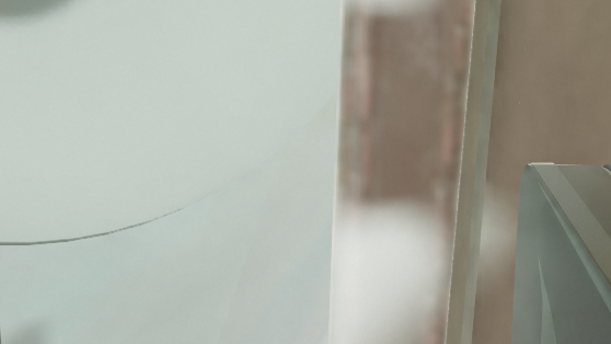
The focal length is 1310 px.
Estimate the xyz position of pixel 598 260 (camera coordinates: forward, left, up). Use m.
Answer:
(0.074, -0.016, -0.005)

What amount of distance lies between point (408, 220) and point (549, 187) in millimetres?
83

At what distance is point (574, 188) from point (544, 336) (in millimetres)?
10

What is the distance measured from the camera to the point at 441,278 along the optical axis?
0.574 ft

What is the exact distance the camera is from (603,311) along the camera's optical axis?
72mm

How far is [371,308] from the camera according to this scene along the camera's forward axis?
0.577ft

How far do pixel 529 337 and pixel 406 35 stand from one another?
0.232 feet

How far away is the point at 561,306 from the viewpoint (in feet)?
0.271

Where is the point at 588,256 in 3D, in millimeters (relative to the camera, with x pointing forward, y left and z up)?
(75, -16, -5)

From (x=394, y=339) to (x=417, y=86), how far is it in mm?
38

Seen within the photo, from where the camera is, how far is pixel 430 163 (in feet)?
0.544

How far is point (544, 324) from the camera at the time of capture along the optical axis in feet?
0.287

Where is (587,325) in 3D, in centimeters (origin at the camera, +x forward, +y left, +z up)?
(7.6, -1.6, -0.9)

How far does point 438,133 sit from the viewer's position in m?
0.164

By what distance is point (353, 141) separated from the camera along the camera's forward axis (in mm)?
165

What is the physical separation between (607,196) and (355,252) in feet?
0.287

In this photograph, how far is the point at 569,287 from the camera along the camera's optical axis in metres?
0.080
